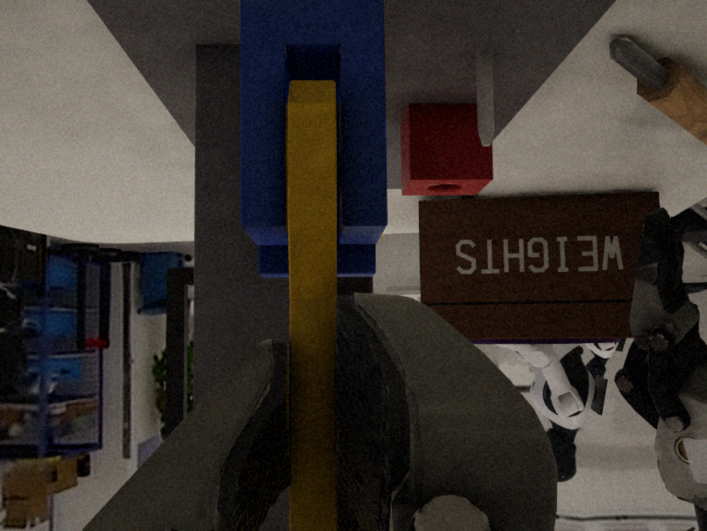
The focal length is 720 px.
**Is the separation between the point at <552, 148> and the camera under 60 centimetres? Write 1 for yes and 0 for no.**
1

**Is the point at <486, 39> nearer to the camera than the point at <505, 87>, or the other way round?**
the point at <486, 39>

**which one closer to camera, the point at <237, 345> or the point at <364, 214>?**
the point at <364, 214>

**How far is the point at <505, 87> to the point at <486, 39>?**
4.6 centimetres

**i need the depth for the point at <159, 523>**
9.0 centimetres

